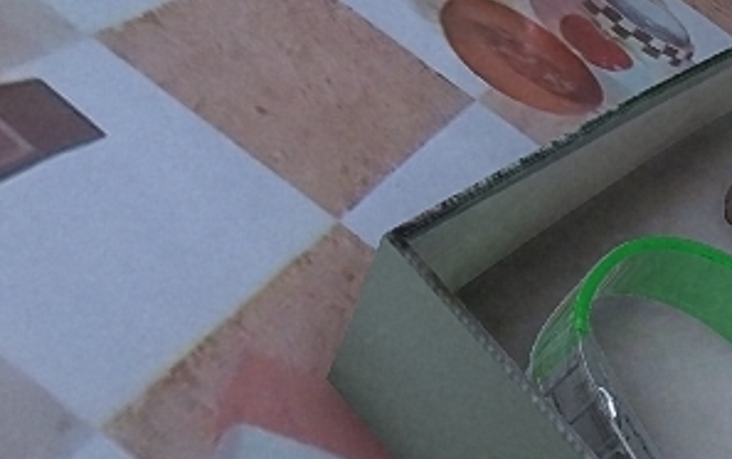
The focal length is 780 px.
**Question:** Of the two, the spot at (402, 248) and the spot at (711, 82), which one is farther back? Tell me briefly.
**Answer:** The spot at (711, 82) is further away.

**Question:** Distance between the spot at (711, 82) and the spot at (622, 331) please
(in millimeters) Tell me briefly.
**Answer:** ~76 mm

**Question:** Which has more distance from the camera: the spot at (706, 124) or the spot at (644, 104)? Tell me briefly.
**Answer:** That's the spot at (706, 124).

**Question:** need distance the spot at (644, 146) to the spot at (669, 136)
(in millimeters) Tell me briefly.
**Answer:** 18 mm

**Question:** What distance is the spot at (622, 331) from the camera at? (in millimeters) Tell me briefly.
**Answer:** Approximately 158 mm.

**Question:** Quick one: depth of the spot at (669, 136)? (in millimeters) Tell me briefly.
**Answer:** Estimated at 202 mm.

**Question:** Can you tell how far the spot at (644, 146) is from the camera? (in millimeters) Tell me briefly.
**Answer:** 189 mm or so.

